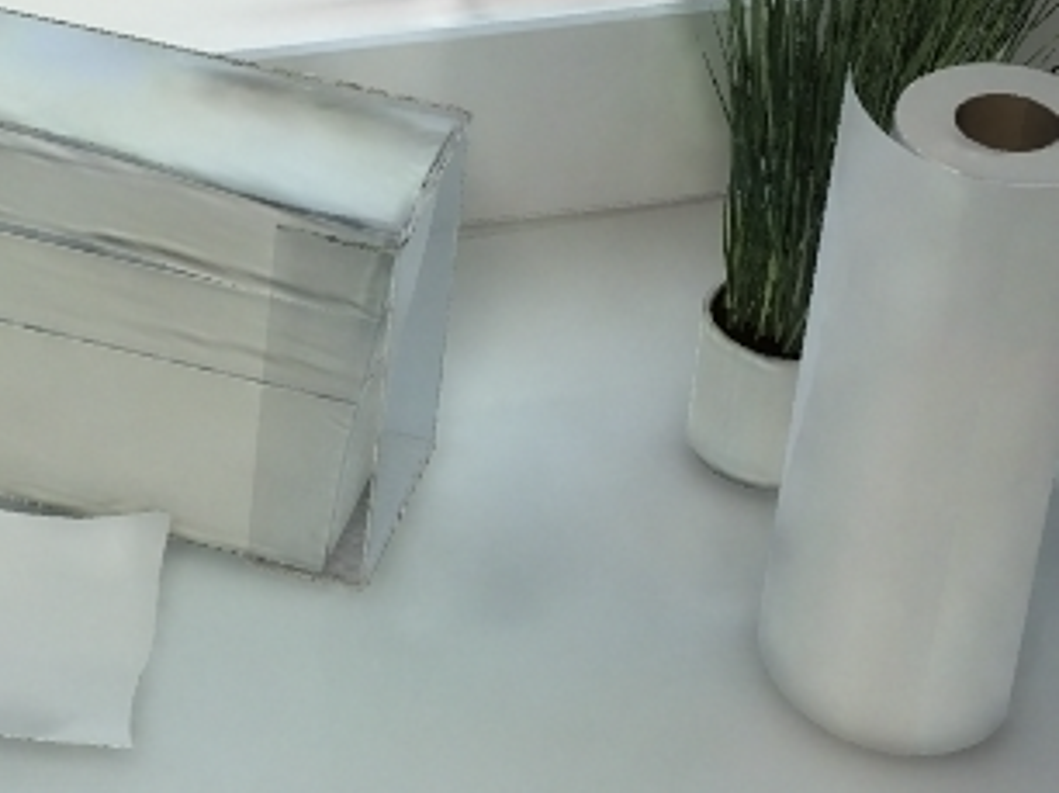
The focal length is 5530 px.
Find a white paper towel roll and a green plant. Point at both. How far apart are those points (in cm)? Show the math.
White paper towel roll: pixel (898, 656), depth ≈ 224.2 cm
Green plant: pixel (811, 84), depth ≈ 232.8 cm
Offset across the image ≈ 24.0 cm
Depth offset = 232.8 - 224.2 = 8.6 cm
Distance = sqrt(offset across the image^2 + depth offset^2) = sqrt(24.0^2 + 8.6^2) = 25.5 cm
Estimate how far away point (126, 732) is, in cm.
224.6
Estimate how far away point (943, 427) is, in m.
2.171
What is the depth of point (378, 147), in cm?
227.6
